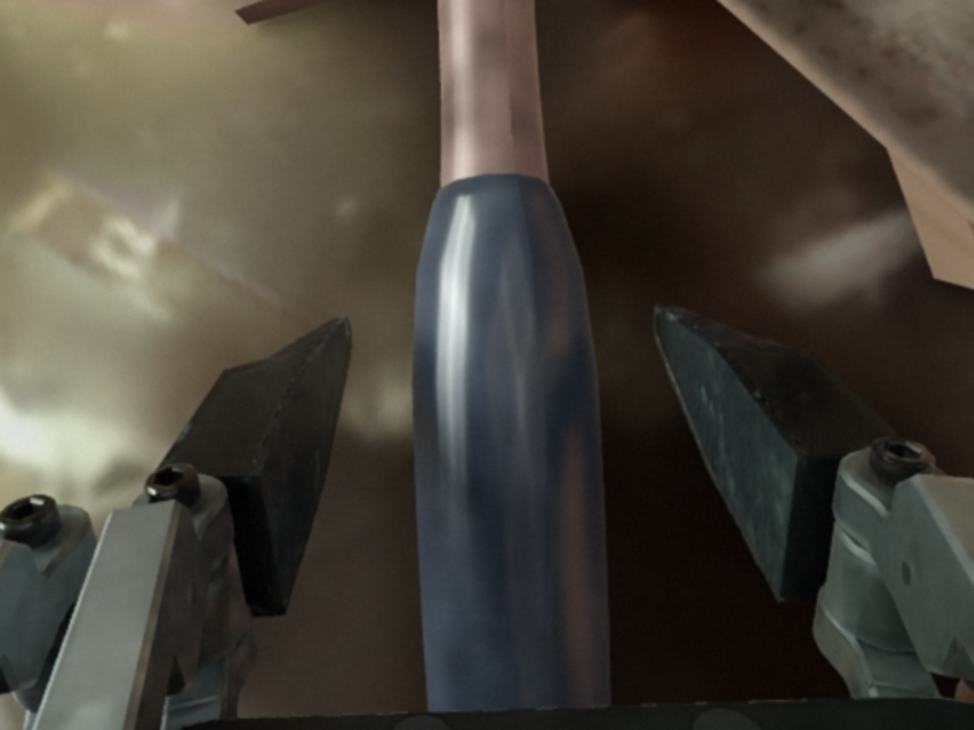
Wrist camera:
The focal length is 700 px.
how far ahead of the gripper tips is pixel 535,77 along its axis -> Roughly 0.02m.
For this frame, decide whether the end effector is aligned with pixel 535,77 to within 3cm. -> No.
